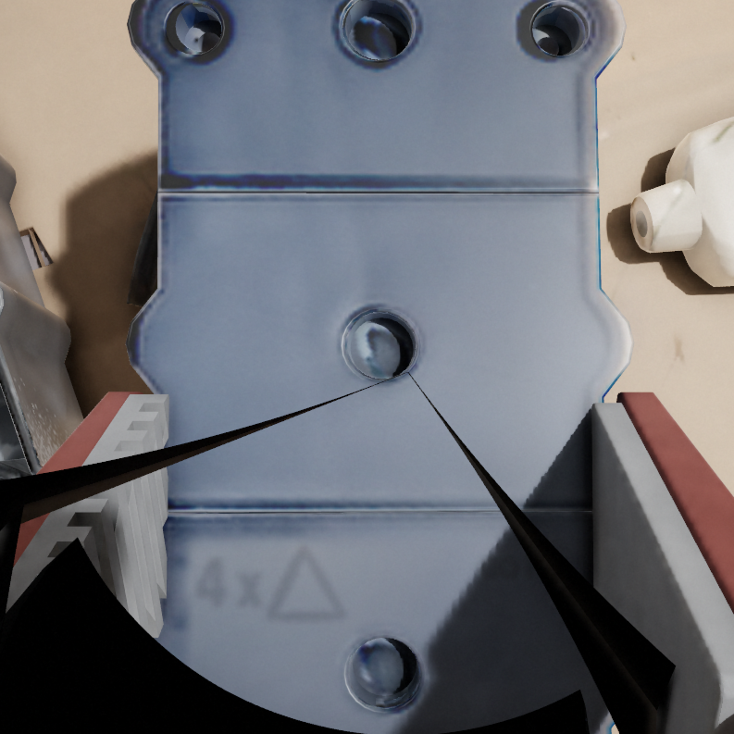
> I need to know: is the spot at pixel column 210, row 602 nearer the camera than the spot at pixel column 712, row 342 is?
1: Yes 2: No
1
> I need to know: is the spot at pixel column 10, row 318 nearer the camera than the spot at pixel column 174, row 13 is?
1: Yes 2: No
2
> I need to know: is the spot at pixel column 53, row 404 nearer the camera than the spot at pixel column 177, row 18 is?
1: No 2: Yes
1
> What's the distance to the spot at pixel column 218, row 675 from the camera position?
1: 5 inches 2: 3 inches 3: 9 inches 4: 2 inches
2
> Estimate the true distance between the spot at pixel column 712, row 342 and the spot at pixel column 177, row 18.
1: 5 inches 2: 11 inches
1
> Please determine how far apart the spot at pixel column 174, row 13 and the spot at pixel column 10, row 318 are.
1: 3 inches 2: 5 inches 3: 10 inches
1
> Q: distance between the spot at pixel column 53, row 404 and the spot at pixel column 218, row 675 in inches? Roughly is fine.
3 inches.
